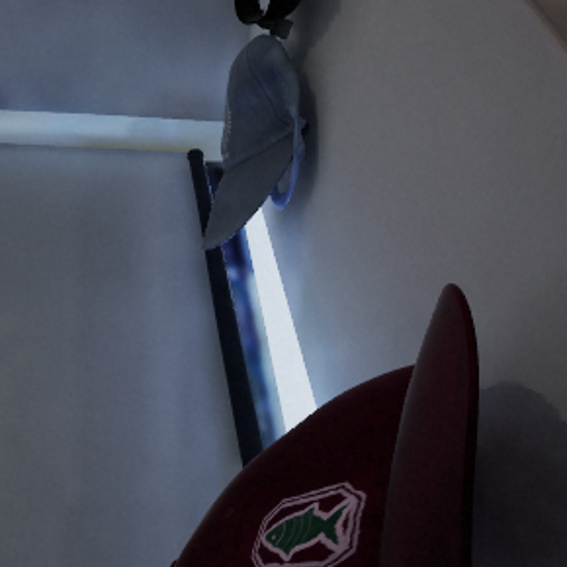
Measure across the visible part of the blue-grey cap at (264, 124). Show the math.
Physical size ~ 15.4 cm
Edges: (249, 220), (279, 39)
Size in the image = sqrt((279 - 249)**2 + (220 - 39)**2) = 183 px
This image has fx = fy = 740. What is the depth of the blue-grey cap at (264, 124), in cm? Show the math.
Distance = focal length * physical size / size in the image = 740 * 15.4 / 183 = 62.3 cm
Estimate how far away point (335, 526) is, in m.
0.272
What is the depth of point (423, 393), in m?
0.246
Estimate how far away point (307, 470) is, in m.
0.305
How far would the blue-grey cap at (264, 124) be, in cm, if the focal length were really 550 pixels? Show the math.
Distance = focal length * physical size / size in the image = 550 * 15.4 / 183 = 46.3 cm
